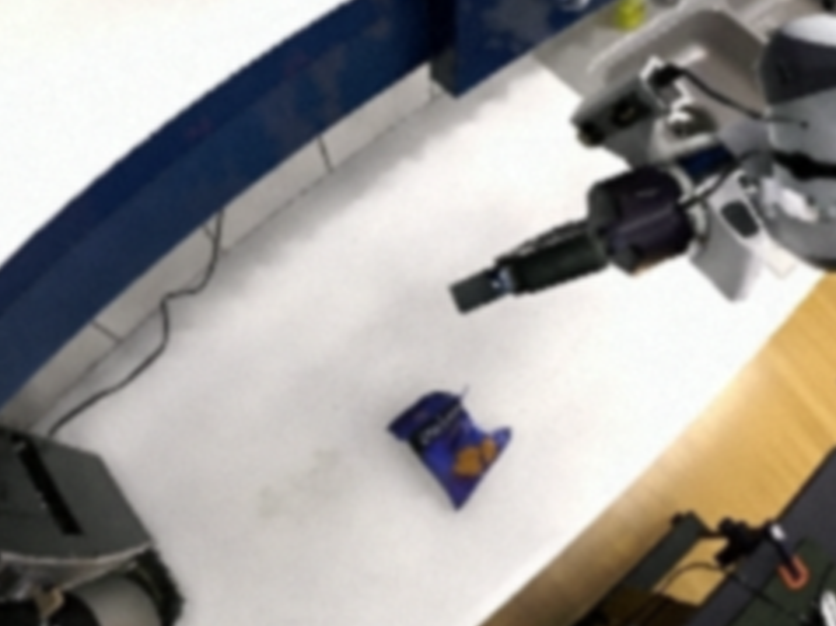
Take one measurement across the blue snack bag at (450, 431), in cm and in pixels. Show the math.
Physical size ~ 11.8 cm
Endpoints: (422, 399), (485, 472)
Apparent size = sqrt((485 - 422)**2 + (472 - 399)**2) = 96 px
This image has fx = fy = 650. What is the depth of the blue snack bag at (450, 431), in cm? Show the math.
Depth = focal length * physical size / apparent size = 650 * 11.8 / 96 = 79.9 cm
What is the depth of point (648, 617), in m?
1.155
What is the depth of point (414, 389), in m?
0.859
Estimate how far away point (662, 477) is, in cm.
167.7
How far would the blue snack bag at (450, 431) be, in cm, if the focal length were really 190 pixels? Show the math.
Depth = focal length * physical size / apparent size = 190 * 11.8 / 96 = 23.4 cm
